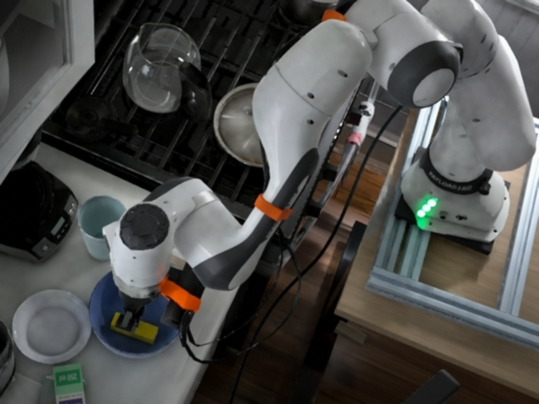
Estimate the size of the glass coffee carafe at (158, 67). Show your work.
Physical size ~ 17.2 cm
Opposite edges: (124, 58), (208, 80)
Apparent size = sqrt((208 - 124)**2 + (80 - 58)**2) = 87 px
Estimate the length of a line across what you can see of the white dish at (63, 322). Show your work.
Physical size ~ 13.4 cm
Opposite edges: (44, 290), (58, 362)
Apparent size = sqrt((58 - 44)**2 + (362 - 290)**2) = 73 px
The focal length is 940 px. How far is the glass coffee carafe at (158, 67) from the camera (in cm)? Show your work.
Depth = focal length * physical size / apparent size = 940 * 17.2 / 87 = 185.8 cm
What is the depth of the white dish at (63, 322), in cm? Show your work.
Depth = focal length * physical size / apparent size = 940 * 13.4 / 73 = 172.5 cm
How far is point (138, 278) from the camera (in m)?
1.385
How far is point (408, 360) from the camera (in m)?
2.725
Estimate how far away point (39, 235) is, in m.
1.704
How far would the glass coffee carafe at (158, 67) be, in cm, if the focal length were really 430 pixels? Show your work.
Depth = focal length * physical size / apparent size = 430 * 17.2 / 87 = 85.0 cm
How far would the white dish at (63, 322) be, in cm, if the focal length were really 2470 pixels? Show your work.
Depth = focal length * physical size / apparent size = 2470 * 13.4 / 73 = 453.4 cm
